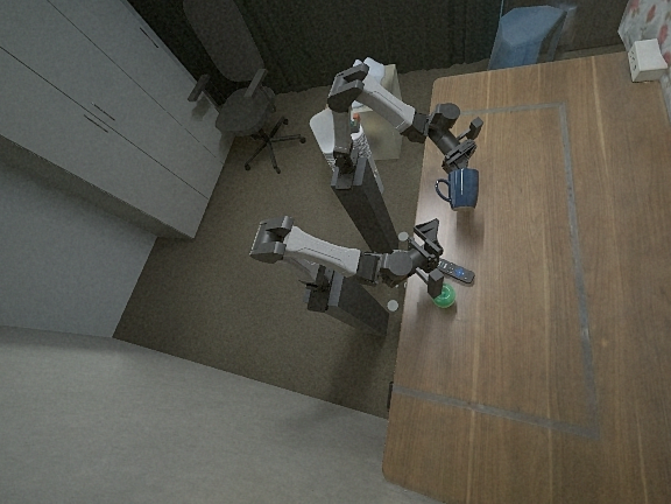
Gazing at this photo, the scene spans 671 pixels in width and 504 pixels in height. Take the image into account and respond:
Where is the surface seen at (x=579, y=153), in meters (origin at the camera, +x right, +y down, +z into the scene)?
(0.802, -0.323, 0.901)

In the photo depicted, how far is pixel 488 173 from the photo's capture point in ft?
3.24

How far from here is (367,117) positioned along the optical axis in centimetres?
190.3

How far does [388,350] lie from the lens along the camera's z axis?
1712mm

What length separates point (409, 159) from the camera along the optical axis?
7.152 feet

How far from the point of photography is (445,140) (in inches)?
33.63

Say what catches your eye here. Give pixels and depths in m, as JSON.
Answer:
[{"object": "white power socket box", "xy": [643, 69], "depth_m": 0.881}, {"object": "black tv remote", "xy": [451, 270], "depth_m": 0.890}, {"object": "mug", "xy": [465, 188], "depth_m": 0.776}]

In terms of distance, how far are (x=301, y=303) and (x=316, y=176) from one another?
42.74 inches

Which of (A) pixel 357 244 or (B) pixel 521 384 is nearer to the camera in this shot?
(B) pixel 521 384

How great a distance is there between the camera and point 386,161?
225.0 cm

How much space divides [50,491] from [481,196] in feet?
3.97

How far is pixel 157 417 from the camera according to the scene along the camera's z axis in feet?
2.94

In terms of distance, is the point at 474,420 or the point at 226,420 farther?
the point at 226,420

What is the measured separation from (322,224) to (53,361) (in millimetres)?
1612

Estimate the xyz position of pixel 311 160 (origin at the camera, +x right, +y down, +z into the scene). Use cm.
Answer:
(-19.5, -80.8, 254.3)

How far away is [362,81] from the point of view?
81.2cm

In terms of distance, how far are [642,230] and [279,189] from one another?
2286mm

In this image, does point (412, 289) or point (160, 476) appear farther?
point (412, 289)
